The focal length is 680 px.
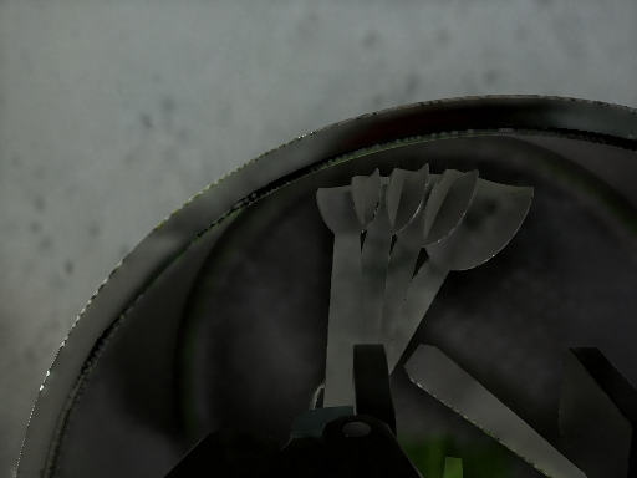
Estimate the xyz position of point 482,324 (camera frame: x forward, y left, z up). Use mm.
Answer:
(212, -51, -27)

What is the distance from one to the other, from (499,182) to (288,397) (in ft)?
0.31

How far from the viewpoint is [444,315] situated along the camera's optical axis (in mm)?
212

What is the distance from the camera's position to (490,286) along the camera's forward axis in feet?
0.69

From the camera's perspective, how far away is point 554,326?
0.692 ft

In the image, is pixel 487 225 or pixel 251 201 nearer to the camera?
pixel 251 201

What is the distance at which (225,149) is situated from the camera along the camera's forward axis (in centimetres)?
21.6

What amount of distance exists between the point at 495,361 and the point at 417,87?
0.09 meters

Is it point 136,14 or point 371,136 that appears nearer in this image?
point 371,136

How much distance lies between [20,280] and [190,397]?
70 millimetres

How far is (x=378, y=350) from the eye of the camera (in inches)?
5.95

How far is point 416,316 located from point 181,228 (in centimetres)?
11.1

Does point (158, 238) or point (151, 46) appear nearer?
point (158, 238)

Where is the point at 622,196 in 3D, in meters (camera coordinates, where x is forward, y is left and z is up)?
(0.193, -0.086, 0.012)

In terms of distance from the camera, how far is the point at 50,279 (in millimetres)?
227

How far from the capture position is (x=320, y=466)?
0.11 m

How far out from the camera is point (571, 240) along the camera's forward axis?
20.6 centimetres

